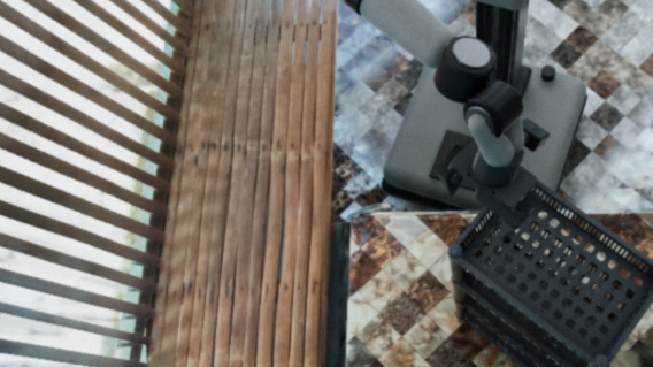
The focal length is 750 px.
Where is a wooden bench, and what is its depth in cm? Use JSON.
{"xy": [263, 336], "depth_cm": 152.2}
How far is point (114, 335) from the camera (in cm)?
144.3
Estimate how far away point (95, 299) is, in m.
1.41
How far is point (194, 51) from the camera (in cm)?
179.7
